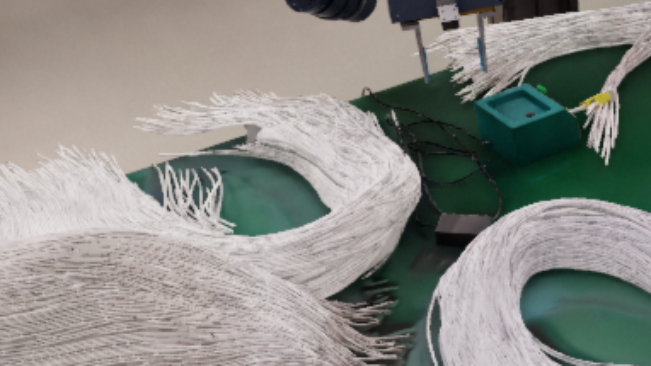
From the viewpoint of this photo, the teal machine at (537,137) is 3.98m away.
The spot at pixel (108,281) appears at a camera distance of 3.60m.
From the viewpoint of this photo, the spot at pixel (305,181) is 4.01m away.
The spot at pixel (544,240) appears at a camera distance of 3.76m.
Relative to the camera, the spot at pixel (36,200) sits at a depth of 3.92m.
